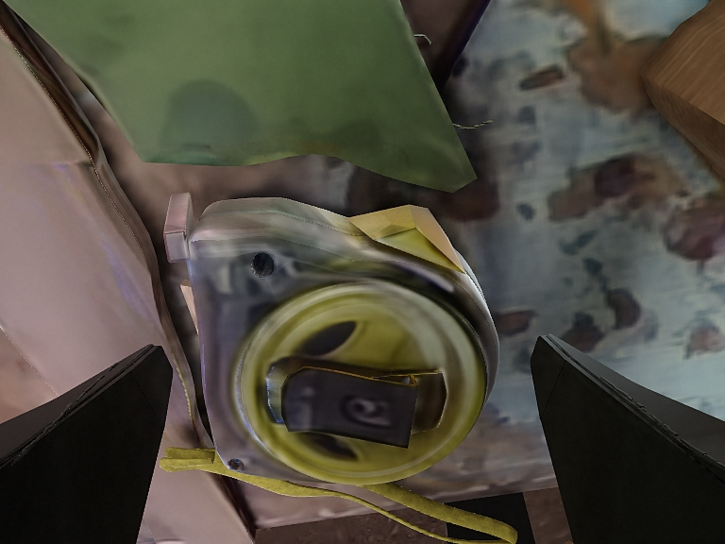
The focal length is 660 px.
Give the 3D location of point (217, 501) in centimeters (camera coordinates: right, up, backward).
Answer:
(-4.3, -6.8, -19.7)

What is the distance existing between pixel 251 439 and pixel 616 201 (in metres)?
0.102

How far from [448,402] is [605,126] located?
70 millimetres

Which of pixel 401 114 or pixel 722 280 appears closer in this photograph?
pixel 401 114

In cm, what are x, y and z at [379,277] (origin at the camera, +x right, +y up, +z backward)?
(0.3, -0.1, -13.4)

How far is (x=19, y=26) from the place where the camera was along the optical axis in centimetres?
13.4

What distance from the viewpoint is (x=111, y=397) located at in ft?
0.392

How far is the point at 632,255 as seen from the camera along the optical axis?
6.39 inches

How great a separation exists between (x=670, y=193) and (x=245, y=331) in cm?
10.2

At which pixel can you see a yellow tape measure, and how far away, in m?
[398,382], 0.138 m

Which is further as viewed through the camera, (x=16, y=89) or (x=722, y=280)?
(x=722, y=280)

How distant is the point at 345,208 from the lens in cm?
15.6

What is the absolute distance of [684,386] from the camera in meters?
0.183

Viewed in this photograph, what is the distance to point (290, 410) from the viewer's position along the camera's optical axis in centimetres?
14.2

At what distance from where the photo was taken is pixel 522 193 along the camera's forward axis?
0.506 ft

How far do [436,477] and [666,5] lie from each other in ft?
0.457

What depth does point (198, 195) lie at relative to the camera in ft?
0.509

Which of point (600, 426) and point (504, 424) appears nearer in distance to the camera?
point (600, 426)
